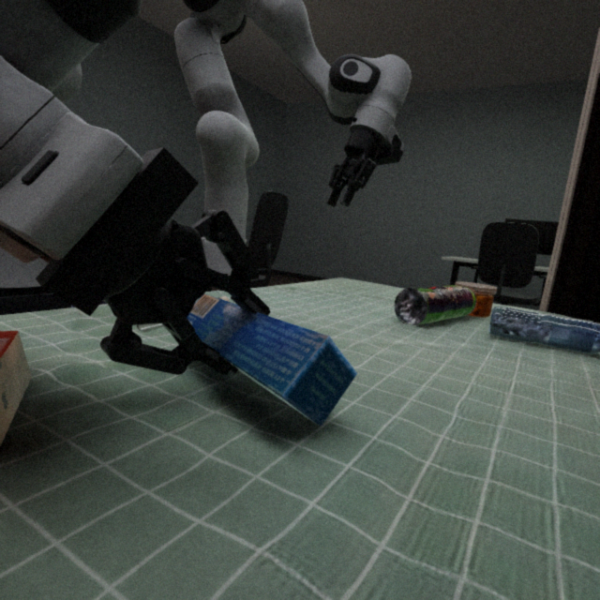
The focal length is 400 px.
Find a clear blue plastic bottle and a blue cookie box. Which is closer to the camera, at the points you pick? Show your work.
Clear blue plastic bottle: at (552, 333), depth ≈ 63.1 cm
Blue cookie box: at (271, 362), depth ≈ 28.7 cm
Comparison: 28.7 < 63.1
Closer: blue cookie box
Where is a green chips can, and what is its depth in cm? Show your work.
Pixel: (454, 297)
Edges: (433, 286), (435, 321)
Apparent size = √((435 − 433)² + (321 − 286)²) = 35 px
Actual size ≈ 6.6 cm
Distance from the camera = focal length × actual size / apparent size = 400 × 6.6 / 35 = 75.4 cm
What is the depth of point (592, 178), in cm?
100.5
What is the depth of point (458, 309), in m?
0.774
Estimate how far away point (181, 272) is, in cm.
28.7
